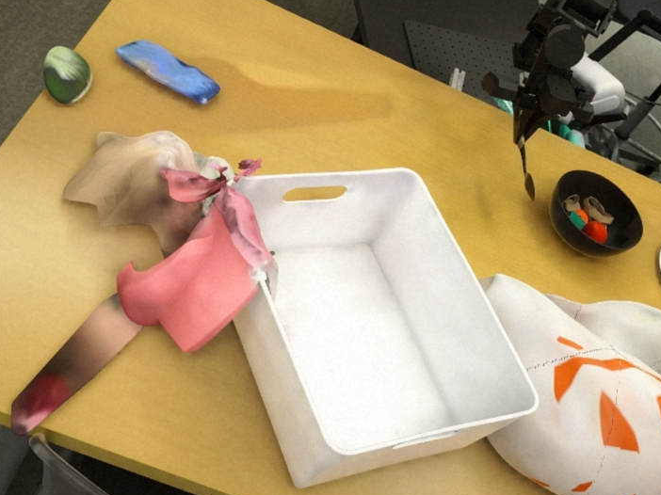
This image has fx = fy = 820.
what is distance between the spot at (600,353) and the pink cloth at (190,312)
Roughly is fine. Answer: About 53 cm, straight-line.
What distance is the pink cloth at (190,312) from the camera at? Roughly is fine. Answer: 98 cm, roughly.
What distance is the white plastic bin at (443,376) from the camera at? Roughly is fine. Answer: It's about 110 cm away.
The spot at (367,263) — depth? Roughly is fine. Answer: Close to 121 cm.
